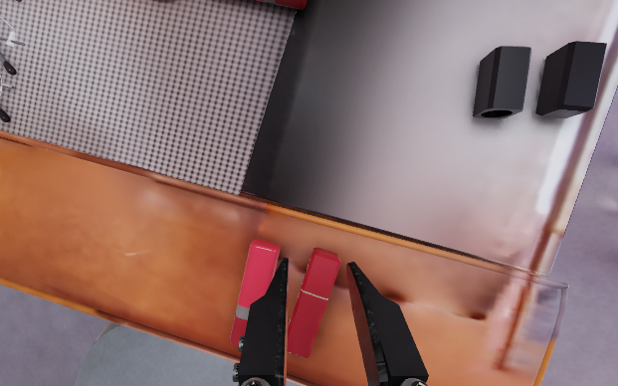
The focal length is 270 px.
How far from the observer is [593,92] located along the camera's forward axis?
0.564 ft

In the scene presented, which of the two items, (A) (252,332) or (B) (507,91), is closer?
(A) (252,332)

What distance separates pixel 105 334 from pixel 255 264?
431 millimetres

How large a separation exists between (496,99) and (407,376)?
0.558ft

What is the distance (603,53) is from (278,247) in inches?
9.05

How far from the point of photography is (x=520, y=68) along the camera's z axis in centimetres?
17.4

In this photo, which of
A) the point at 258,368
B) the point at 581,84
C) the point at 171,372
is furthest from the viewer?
the point at 171,372

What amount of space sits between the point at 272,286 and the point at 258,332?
24 mm

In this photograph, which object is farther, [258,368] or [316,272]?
[316,272]

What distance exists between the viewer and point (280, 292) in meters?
0.102

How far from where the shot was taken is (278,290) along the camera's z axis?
0.345ft

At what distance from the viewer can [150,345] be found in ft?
1.305

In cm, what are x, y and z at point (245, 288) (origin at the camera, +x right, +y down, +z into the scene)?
(-4.7, 6.8, 18.3)

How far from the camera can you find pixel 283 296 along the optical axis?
0.327 ft

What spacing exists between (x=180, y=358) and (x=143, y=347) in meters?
0.064

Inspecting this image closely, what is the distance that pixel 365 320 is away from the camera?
0.312 feet

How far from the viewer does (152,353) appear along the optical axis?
396 millimetres

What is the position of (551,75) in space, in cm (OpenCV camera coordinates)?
(15.2, -7.4, 18.3)

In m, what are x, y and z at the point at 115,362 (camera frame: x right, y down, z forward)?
(-0.316, 0.276, 0.399)

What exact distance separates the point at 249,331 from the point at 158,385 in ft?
1.493

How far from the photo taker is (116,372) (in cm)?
39.7

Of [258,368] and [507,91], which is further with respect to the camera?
[507,91]

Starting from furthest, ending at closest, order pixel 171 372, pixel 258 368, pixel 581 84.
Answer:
pixel 171 372 → pixel 581 84 → pixel 258 368
